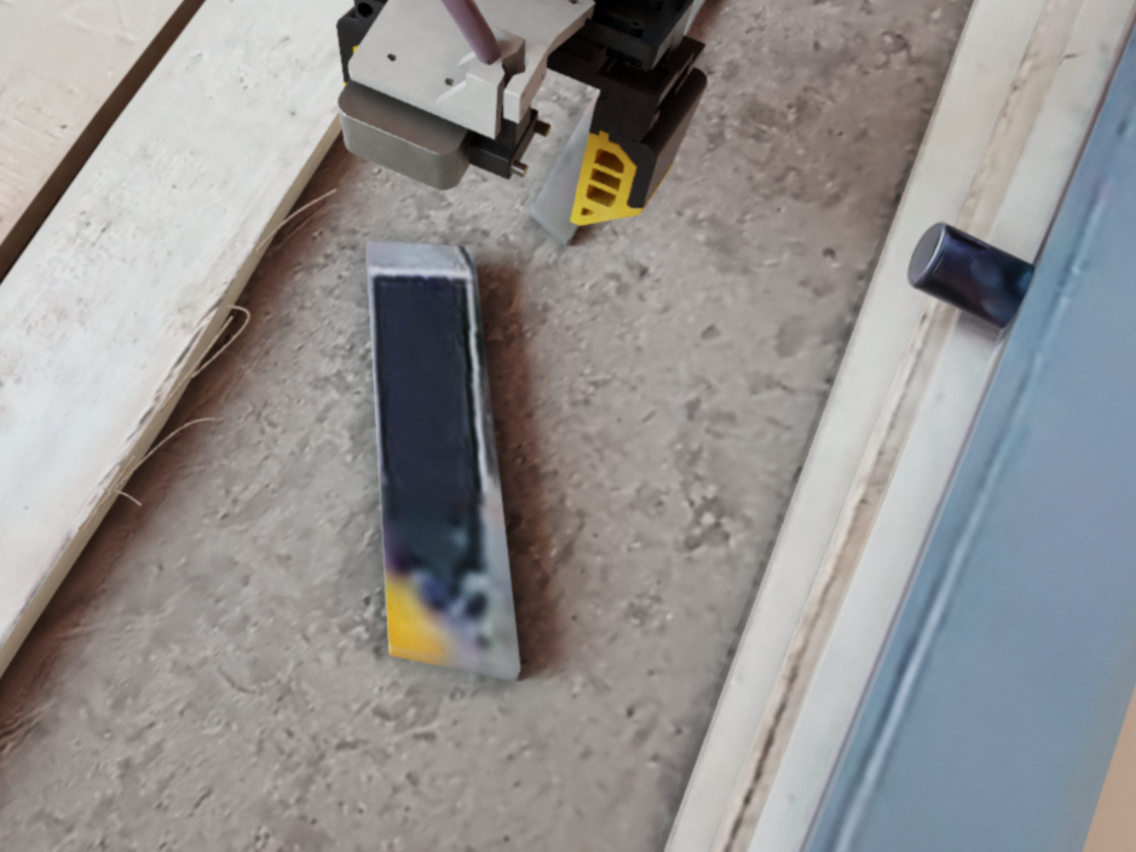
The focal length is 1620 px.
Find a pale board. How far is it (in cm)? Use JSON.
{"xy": [904, 379], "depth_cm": 64.5}
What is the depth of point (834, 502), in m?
0.635
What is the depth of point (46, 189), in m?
0.651
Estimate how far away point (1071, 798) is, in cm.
53.7
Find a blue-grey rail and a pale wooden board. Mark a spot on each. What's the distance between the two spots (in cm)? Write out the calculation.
Blue-grey rail: pixel (1056, 536), depth: about 57.5 cm
Pale wooden board: pixel (128, 314), depth: about 62.9 cm
Gap in the image plane: about 35.5 cm
Depth gap = 62.9 - 57.5 = 5.4 cm
Total distance = sqrt(gap in the image plane^2 + depth gap^2) = sqrt(35.5^2 + 5.4^2) = 35.9 cm
